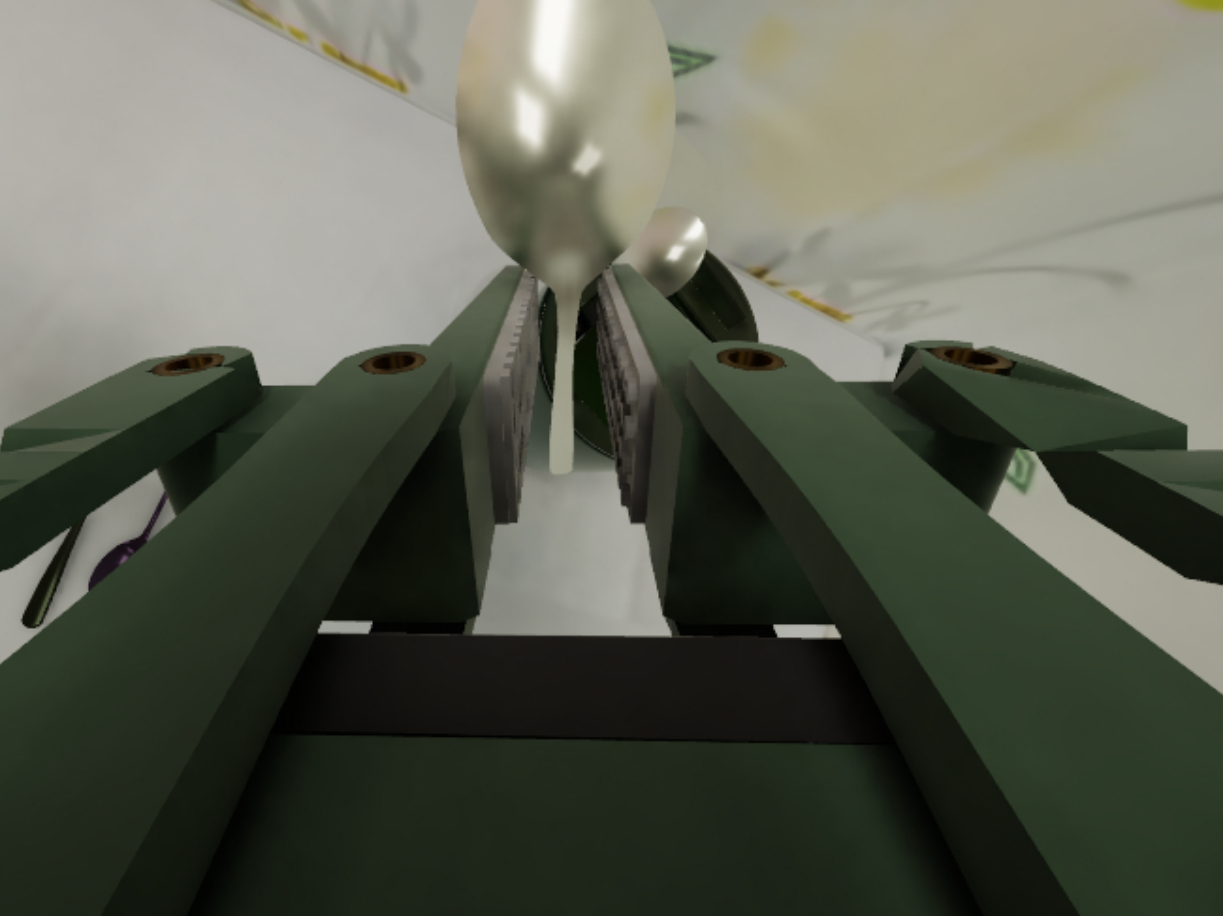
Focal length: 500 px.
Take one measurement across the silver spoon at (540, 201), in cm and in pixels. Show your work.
Actual size ≈ 3.4 cm
Edge pixels: (474, 201), (656, 201)
Size in the image = 656 - 474 = 182 px
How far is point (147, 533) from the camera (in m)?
0.40
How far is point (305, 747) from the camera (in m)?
0.02
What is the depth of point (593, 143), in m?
0.08
